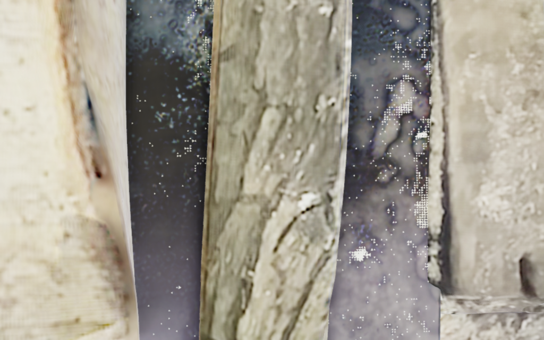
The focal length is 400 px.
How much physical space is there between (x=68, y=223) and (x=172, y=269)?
0.428 feet

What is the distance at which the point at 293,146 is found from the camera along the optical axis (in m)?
0.32

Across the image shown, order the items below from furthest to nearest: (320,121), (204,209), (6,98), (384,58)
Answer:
(384,58)
(204,209)
(320,121)
(6,98)

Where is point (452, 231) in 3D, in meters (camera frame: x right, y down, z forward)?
(0.159, 0.054, 0.355)

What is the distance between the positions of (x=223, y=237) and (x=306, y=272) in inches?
2.88

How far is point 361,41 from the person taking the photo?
14.39 inches

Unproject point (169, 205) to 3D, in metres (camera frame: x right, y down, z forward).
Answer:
(-0.090, 0.031, 0.353)

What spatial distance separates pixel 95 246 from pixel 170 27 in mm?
210

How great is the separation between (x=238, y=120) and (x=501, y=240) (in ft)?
0.82

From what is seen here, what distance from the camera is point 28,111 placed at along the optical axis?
0.776ft

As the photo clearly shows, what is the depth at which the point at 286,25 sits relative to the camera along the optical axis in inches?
12.46

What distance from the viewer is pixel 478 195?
13.98 inches

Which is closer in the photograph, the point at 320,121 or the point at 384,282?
the point at 320,121

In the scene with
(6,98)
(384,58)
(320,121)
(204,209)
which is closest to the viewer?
(6,98)

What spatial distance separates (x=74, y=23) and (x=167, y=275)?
0.21 meters

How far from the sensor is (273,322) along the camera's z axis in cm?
32.9

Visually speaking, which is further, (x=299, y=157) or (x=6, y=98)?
(x=299, y=157)

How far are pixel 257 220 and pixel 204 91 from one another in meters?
0.12

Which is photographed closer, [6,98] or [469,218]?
[6,98]

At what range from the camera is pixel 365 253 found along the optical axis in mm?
359

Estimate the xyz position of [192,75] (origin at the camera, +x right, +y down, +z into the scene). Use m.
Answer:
(-0.070, -0.083, 0.357)

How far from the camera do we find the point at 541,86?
1.201 ft

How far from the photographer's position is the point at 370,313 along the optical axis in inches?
14.06
